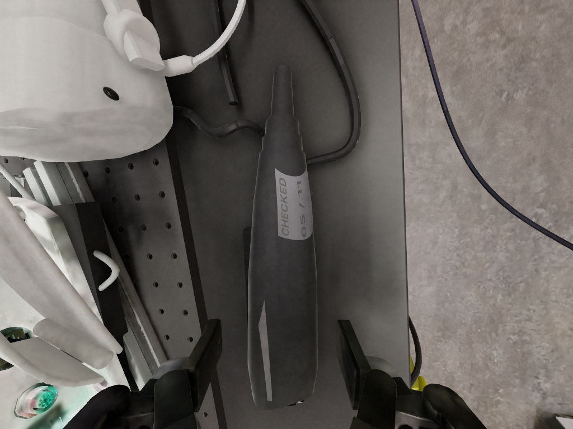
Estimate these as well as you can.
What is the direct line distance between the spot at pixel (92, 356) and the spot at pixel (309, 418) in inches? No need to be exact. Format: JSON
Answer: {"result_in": 7}
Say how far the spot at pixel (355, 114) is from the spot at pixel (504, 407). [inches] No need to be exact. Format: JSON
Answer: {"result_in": 52}
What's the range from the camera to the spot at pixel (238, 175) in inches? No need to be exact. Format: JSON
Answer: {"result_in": 7}
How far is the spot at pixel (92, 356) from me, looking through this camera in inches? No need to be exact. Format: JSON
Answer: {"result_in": 4}
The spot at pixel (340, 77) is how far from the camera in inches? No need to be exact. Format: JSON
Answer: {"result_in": 6}
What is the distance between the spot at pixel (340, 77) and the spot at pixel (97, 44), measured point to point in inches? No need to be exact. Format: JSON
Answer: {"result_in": 5}
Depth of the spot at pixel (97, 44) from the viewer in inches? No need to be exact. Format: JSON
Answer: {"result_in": 4}
